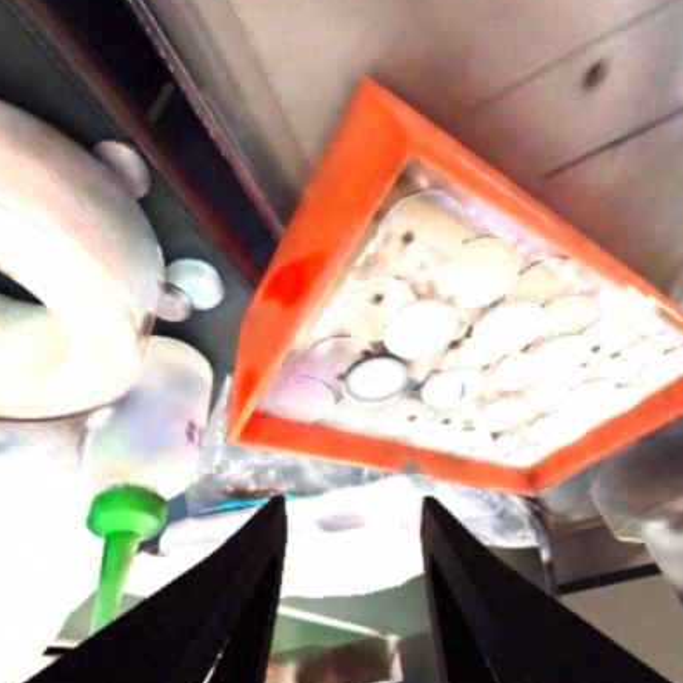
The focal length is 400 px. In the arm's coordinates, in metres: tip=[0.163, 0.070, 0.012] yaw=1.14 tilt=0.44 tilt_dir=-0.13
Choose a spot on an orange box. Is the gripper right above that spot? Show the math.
Orange box: pixel (362, 173)
Going straight down, the gripper lands at: (334, 368)
Error right in the image ≈ 0.009 m
Error up in the image ≈ 0.068 m
Image right, in the arm's axes = (cos(yaw), sin(yaw)) = (cos(1.14), sin(1.14)) = (0.418, 0.909)
Image up, in the arm's axes = (-sin(yaw), cos(yaw)) = (-0.909, 0.418)
Move = error right · image right + error up · image up = 0.009 · (0.418, 0.909) + 0.068 · (-0.909, 0.418) = (-0.058, 0.037) m
Target = tip + move = (0.163, 0.070) + (-0.058, 0.037) = (0.105, 0.107) m
Length of the move = √((-0.058)² + 0.037²) = 0.069 m
Lined up (within 0.02 m)? 0.069 ≥ 0.02, so no
